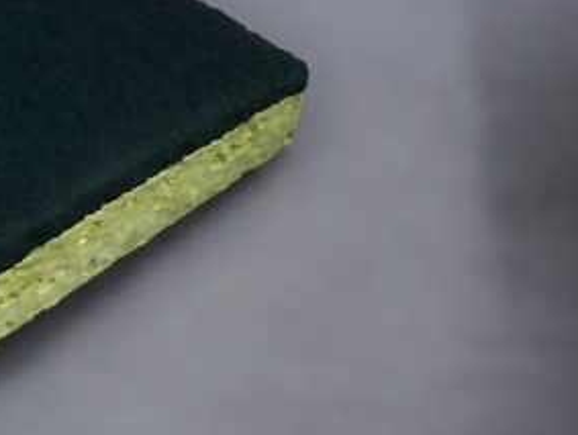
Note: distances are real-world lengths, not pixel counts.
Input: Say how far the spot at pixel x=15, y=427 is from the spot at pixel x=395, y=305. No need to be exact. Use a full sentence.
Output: Taking depth into account, the spot at pixel x=15, y=427 and the spot at pixel x=395, y=305 are 0.06 meters apart.
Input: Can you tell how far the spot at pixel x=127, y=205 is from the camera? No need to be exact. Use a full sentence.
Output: The distance from the camera to the spot at pixel x=127, y=205 is 0.22 meters.
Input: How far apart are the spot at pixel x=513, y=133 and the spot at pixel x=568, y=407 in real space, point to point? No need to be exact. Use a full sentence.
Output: Measured point to point, the spot at pixel x=513, y=133 and the spot at pixel x=568, y=407 are 0.06 meters apart.
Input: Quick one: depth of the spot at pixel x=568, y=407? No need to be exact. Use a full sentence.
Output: The estimated depth of the spot at pixel x=568, y=407 from the camera is 0.22 meters.
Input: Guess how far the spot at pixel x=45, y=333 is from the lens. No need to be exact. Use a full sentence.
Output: The camera sees the spot at pixel x=45, y=333 at a depth of 0.22 meters.
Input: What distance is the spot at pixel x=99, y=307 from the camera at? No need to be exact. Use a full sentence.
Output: Looking through the camera, the spot at pixel x=99, y=307 is about 0.23 meters away.
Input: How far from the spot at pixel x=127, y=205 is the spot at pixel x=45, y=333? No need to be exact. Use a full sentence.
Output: The spot at pixel x=45, y=333 and the spot at pixel x=127, y=205 sit about 0.02 meters from each other.
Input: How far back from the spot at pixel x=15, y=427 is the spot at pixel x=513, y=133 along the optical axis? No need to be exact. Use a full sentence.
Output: The depth of the spot at pixel x=513, y=133 exceeds that of the spot at pixel x=15, y=427 by 0.06 meters.
